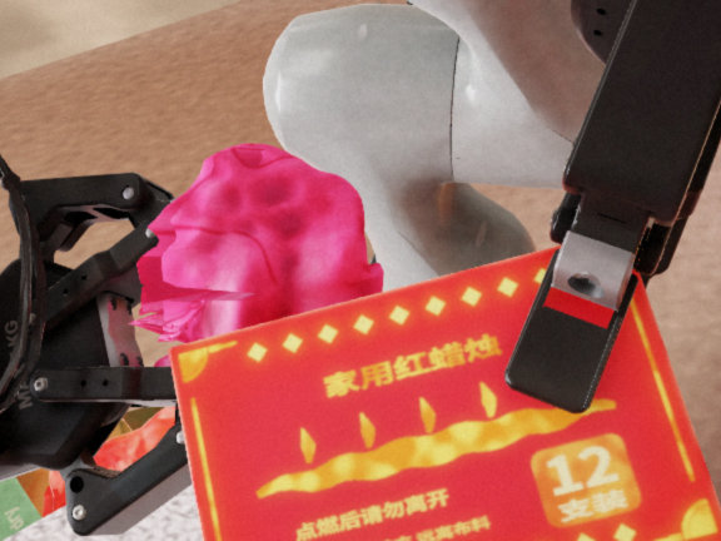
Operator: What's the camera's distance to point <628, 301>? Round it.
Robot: About 28cm.
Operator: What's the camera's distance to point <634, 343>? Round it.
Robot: About 28cm.
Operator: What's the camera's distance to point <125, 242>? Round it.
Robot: About 41cm.
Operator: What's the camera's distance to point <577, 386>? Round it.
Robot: About 27cm.
